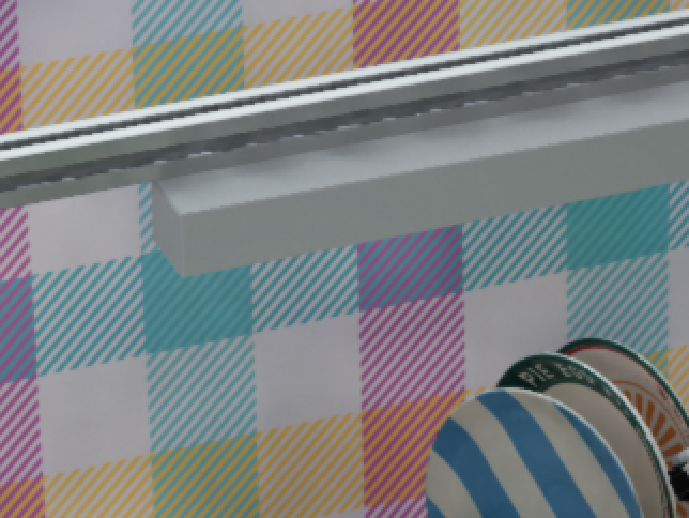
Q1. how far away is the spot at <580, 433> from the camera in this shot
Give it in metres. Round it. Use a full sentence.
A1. In this image, the depth of the spot at <580, 433> is roughly 3.9m.

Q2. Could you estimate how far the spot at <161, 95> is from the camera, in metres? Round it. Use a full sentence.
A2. The distance from the camera to the spot at <161, 95> is 4.2m.

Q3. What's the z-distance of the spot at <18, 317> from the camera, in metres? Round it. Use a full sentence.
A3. The range from the camera to the spot at <18, 317> is 4.2m.

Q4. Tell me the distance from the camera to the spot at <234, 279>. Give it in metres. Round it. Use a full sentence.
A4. From where the picture was taken, the spot at <234, 279> is about 4.3m away.

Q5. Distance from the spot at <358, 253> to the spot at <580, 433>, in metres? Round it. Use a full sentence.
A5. Measured in 3D, the distance from the spot at <580, 433> to the spot at <358, 253> is 0.4m.

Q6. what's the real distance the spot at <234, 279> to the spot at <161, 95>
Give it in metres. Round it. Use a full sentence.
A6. The straight-line distance between the spot at <234, 279> and the spot at <161, 95> is 0.2m.

